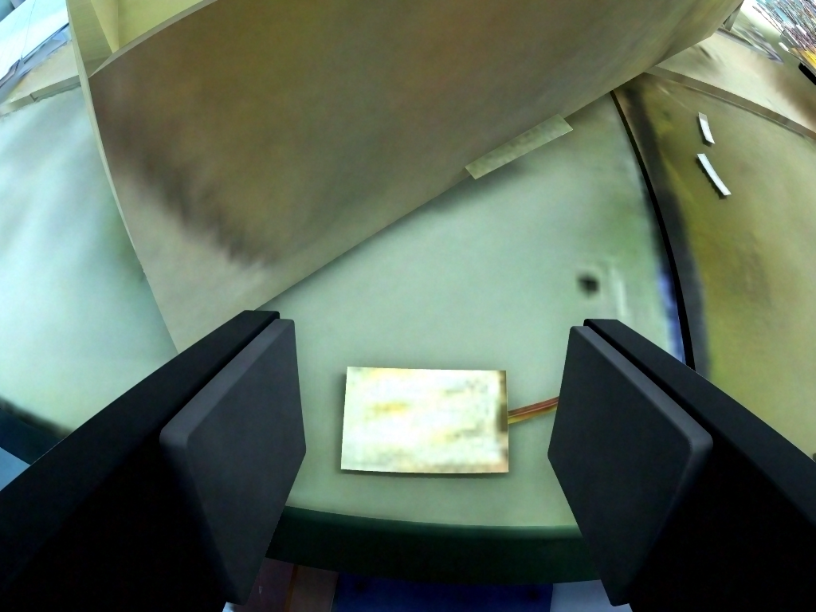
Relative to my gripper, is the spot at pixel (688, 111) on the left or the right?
right

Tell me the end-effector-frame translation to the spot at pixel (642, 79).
97 mm right; 92 mm up; 101 mm forward

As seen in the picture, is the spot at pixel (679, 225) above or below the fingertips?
above

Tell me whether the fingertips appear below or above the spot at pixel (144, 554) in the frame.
above

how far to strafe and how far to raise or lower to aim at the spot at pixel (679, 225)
81 mm right; 29 mm up

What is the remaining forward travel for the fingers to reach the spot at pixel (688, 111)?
90 mm

